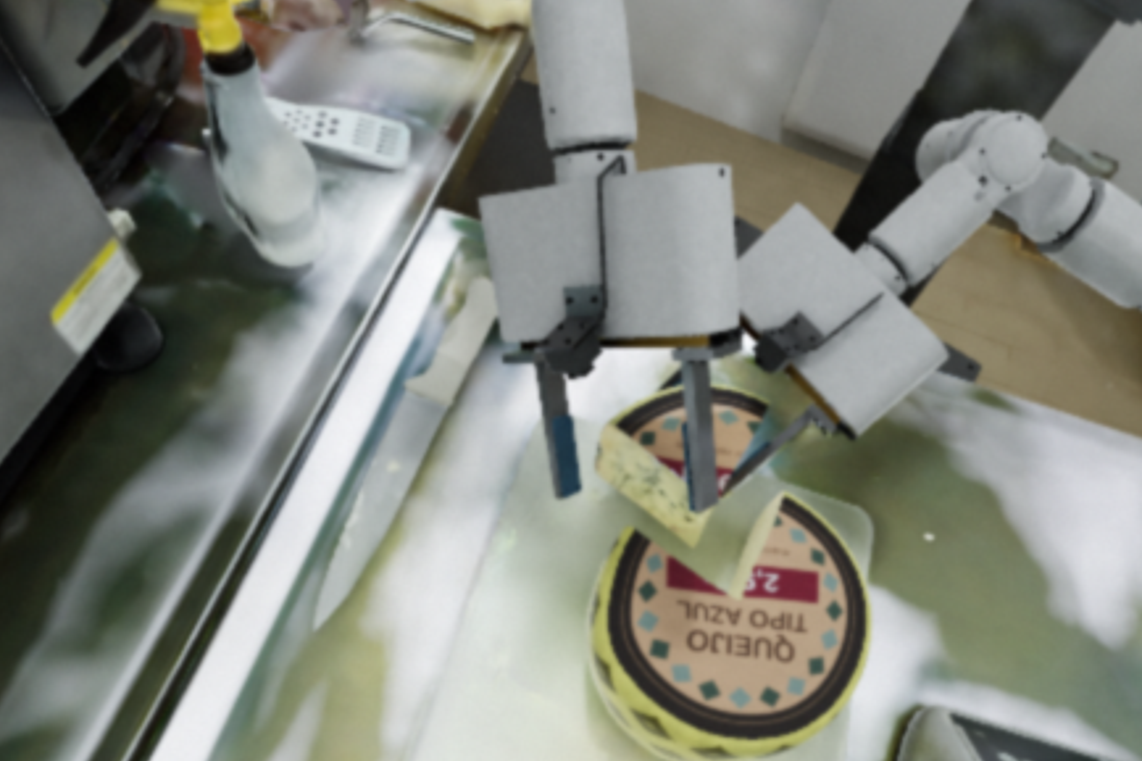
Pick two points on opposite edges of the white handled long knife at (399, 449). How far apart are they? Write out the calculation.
Actual size: about 32.2 cm
Endpoints: (313, 619), (486, 279)
Apparent size = sqrt((486 - 313)^2 + (619 - 279)^2) = 381 px
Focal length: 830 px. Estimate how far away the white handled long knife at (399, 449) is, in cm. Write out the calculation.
Depth = focal length * actual size / apparent size = 830 * 32.2 / 381 = 70.1 cm
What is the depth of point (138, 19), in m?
0.53
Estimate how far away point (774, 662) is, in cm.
56.6
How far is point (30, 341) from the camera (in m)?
0.55
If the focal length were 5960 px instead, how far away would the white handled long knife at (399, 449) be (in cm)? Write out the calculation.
Depth = focal length * actual size / apparent size = 5960 * 32.2 / 381 = 503.7 cm
